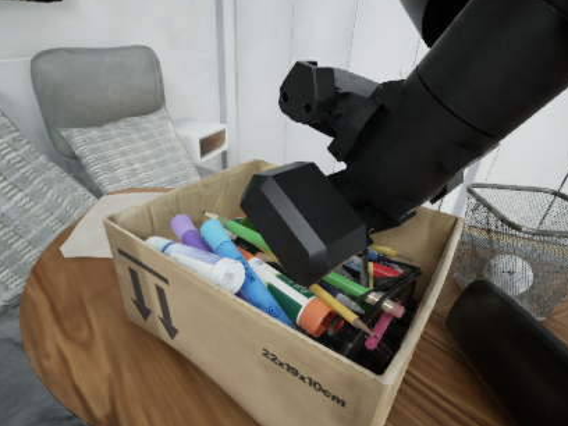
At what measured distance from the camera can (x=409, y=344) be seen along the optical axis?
16.8 centimetres

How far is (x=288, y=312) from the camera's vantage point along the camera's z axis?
0.232m

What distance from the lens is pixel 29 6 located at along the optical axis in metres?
1.179

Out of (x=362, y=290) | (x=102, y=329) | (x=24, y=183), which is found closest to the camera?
(x=362, y=290)

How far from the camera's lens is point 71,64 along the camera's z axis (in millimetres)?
1154

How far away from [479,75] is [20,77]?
146.4 centimetres

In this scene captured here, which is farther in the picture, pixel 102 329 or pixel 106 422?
pixel 102 329

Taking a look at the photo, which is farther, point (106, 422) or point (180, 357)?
point (180, 357)

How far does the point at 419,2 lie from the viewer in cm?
18.7

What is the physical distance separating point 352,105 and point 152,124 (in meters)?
1.320

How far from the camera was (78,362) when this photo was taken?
257 millimetres

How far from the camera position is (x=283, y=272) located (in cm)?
28.4

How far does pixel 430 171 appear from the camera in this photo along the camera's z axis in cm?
17.8

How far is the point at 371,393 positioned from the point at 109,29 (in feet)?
6.004

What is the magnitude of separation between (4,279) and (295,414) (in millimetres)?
843

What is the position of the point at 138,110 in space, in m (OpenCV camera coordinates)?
(-0.649, -0.450, 1.447)

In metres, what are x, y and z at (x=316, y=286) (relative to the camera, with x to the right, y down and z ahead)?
(0.023, 0.054, 0.243)
